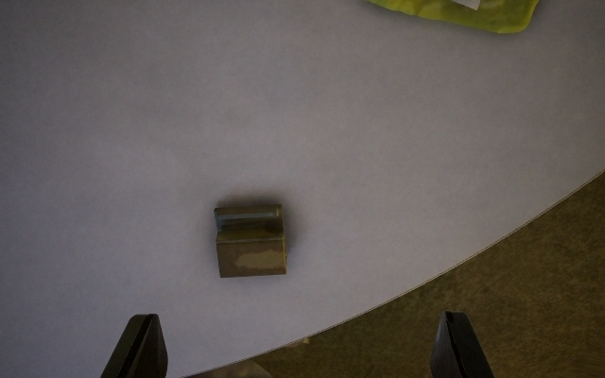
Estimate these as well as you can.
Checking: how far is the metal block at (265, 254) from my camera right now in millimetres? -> 264 millimetres
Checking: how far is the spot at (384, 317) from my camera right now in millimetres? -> 1321 millimetres
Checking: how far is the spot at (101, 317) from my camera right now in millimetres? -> 311 millimetres
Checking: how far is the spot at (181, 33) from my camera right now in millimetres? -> 214 millimetres
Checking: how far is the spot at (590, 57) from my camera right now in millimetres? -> 225 millimetres
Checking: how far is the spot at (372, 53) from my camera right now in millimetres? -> 221 millimetres
